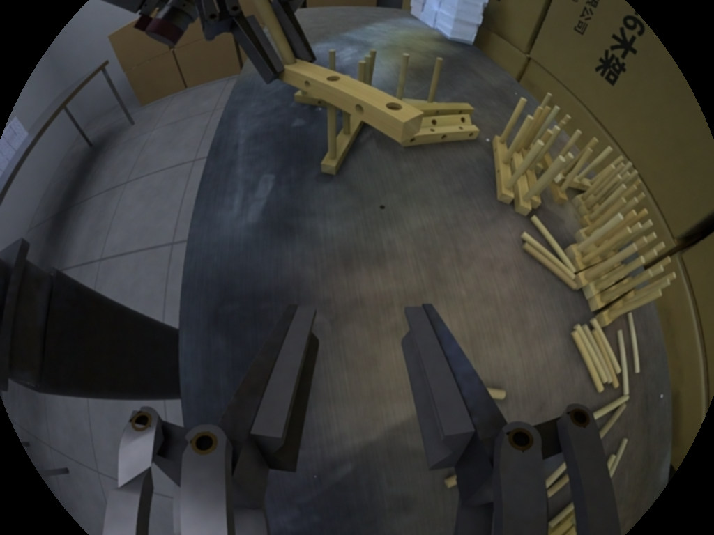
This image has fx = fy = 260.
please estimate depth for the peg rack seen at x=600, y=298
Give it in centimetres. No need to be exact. 23 centimetres
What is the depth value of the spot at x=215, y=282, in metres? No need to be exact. 0.24 metres
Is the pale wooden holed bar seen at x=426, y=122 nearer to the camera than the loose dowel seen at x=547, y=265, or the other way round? the loose dowel
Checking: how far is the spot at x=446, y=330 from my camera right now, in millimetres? 86 millimetres
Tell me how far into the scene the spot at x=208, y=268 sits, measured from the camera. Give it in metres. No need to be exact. 0.24 metres
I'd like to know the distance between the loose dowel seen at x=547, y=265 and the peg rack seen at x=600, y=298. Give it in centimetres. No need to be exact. 10 centimetres
